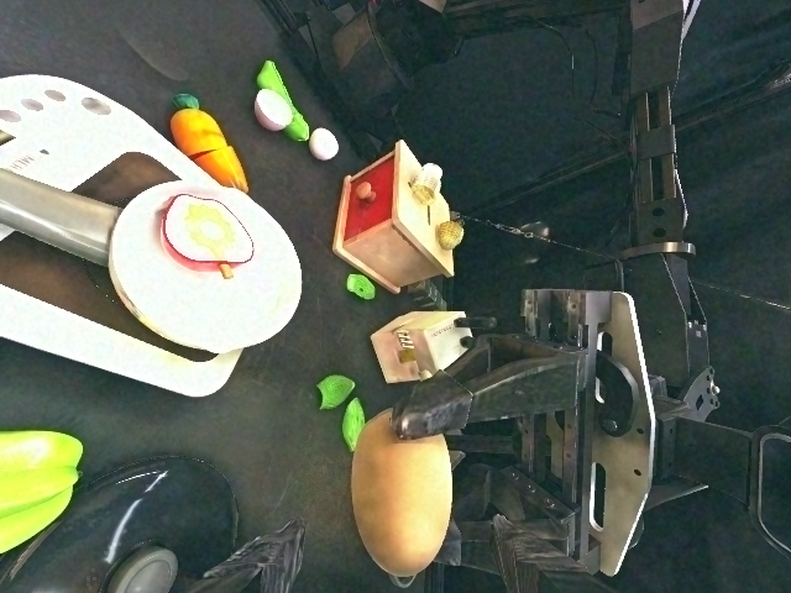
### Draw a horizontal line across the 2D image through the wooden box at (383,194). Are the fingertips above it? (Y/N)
N.

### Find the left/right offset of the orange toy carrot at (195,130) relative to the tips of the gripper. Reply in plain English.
I need to move sideways to line up with the orange toy carrot at (195,130), and the move is 16.4 cm left.

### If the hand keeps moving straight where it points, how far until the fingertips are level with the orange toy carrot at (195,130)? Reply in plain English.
The along-axis distance from the fingertips to the orange toy carrot at (195,130) works out to 14.0 cm.

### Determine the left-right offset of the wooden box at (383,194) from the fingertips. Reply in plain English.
The side-to-side move that centers the gripper on the wooden box at (383,194) is 1.6 cm left.

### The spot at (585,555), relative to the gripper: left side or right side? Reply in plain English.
The lateral correction needed for the spot at (585,555) is to the right.

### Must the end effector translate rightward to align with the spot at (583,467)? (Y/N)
Y

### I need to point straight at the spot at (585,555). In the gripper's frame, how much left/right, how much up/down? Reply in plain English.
In the gripper's own frame, pointing the fingers straight at the spot at (585,555) calls for a shift of 9.6 cm right and 5.3 cm down.

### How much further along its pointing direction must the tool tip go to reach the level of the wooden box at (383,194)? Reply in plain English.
Ignoring sideways offset, the wooden box at (383,194) is ahead of the fingertips along the tool axis by 28.3 cm.

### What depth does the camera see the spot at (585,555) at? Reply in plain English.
The spot at (585,555) is at a depth of 14.0 cm.

